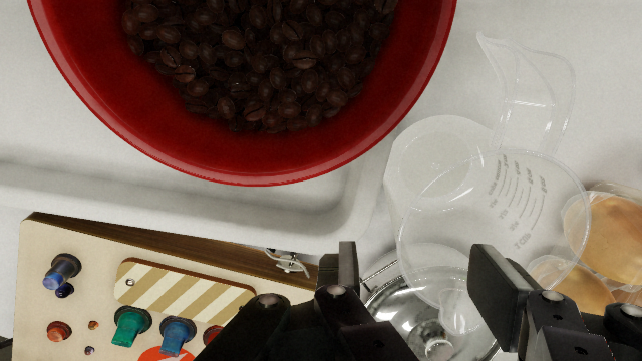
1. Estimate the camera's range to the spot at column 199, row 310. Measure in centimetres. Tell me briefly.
About 25.1 cm from the camera.
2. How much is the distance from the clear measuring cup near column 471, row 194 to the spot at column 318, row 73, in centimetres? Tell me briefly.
About 12.9 cm apart.
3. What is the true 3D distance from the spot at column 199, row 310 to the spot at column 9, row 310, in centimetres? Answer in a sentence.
That's roughly 14.8 cm.
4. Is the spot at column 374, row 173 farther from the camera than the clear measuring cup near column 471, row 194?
no
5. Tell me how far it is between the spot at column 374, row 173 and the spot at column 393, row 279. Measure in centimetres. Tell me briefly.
Around 6.6 cm.
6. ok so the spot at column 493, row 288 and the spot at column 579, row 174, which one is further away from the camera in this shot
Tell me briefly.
Farther: the spot at column 579, row 174
